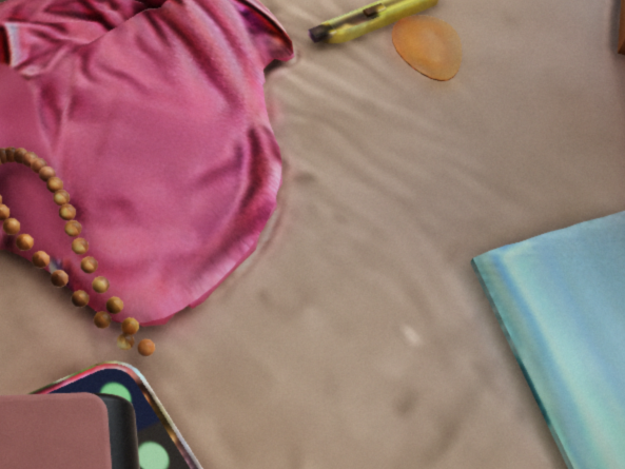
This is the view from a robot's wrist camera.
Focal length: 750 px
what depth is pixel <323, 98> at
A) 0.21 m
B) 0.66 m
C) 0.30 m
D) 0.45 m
D

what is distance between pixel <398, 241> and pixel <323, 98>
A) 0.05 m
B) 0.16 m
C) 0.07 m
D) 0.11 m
D

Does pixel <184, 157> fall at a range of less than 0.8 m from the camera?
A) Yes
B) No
A

